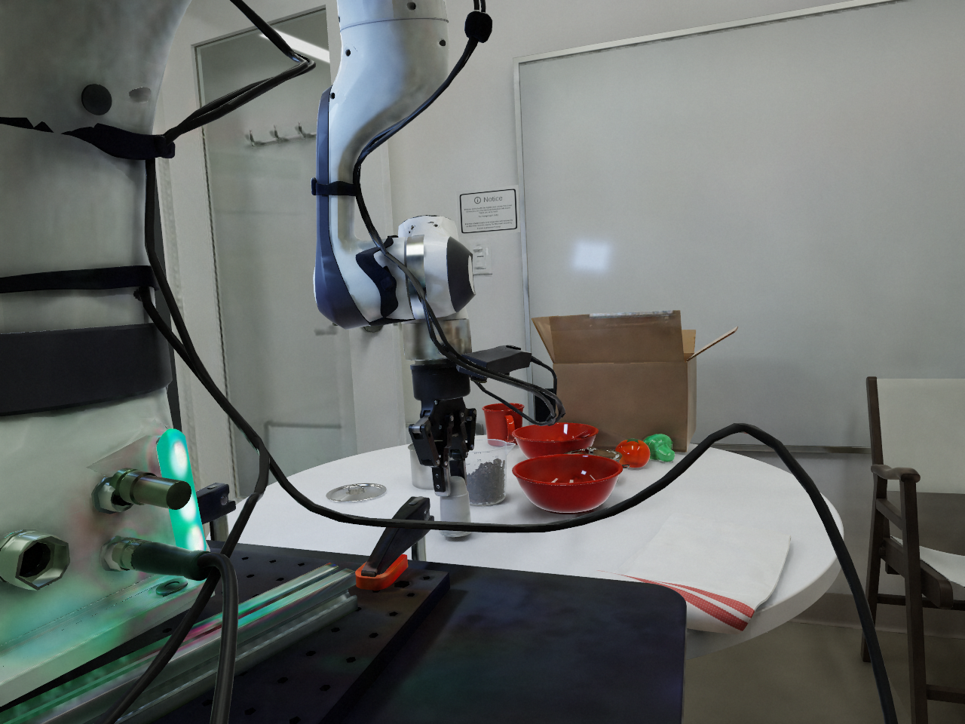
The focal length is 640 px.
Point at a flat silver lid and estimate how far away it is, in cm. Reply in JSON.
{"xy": [352, 491], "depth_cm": 106.5}
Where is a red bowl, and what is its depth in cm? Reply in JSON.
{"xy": [575, 477], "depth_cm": 100.4}
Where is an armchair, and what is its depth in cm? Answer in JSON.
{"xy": [924, 418], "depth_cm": 168.3}
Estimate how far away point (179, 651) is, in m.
0.314
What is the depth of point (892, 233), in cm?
177.0
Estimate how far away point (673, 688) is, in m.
0.326
